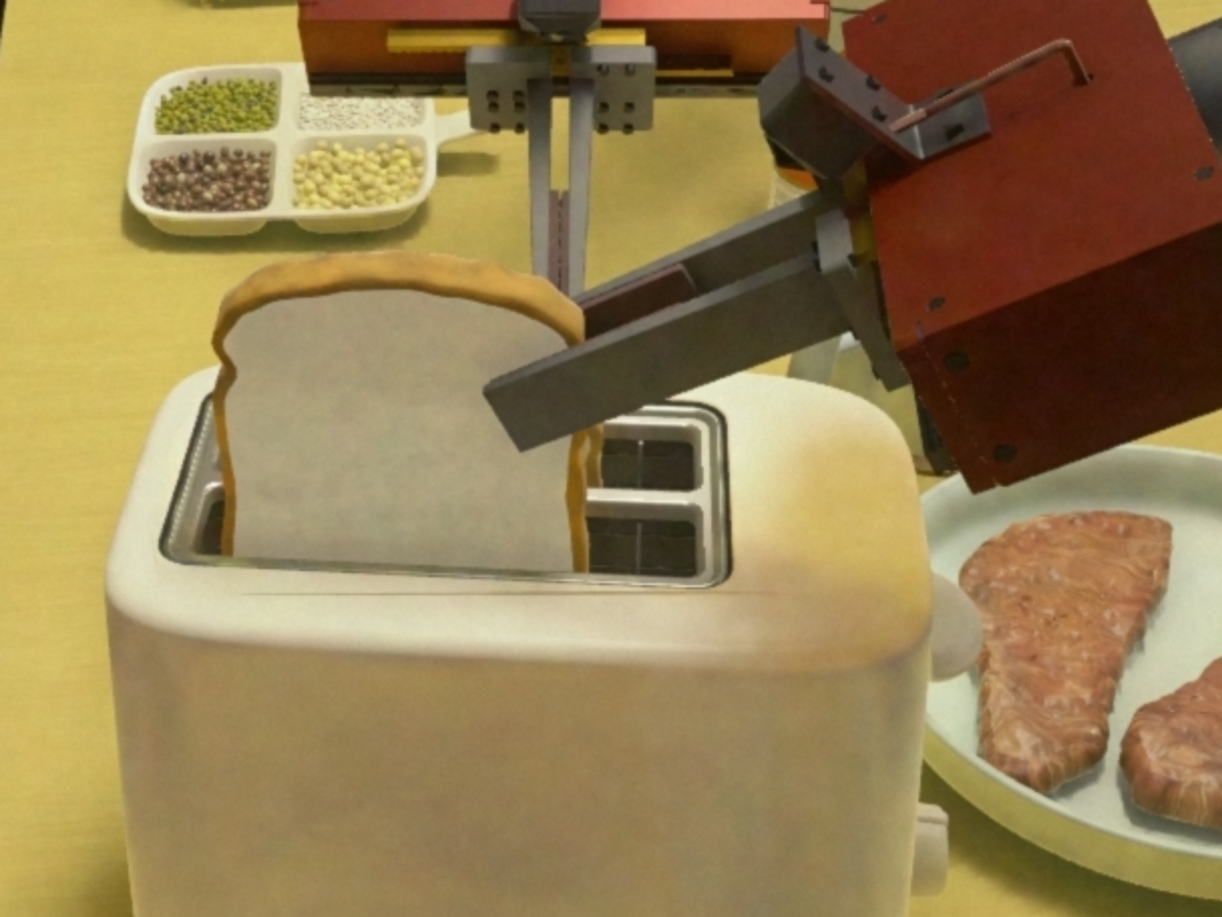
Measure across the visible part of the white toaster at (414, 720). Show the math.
Real span ~ 20.8 cm
Edge pixels: (114, 716), (924, 729)
Apparent span = sqrt((924 - 114)**2 + (729 - 716)**2) = 810 px
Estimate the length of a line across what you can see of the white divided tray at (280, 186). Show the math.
Real span ~ 15.4 cm
Edge pixels: (132, 151), (447, 144)
Apparent span = sqrt((447 - 132)**2 + (151 - 144)**2) = 315 px
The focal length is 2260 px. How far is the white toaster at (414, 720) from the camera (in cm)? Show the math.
Distance = focal length * real span / apparent span = 2260 * 20.8 / 810 = 58.0 cm
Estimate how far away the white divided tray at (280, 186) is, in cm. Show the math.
Distance = focal length * real span / apparent span = 2260 * 15.4 / 315 = 110.5 cm
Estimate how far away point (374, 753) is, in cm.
58.1
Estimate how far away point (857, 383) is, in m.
0.896
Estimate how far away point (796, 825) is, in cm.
57.8
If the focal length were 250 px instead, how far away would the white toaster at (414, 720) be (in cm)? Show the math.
Distance = focal length * real span / apparent span = 250 * 20.8 / 810 = 6.4 cm
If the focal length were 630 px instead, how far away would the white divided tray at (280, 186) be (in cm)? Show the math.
Distance = focal length * real span / apparent span = 630 * 15.4 / 315 = 30.8 cm
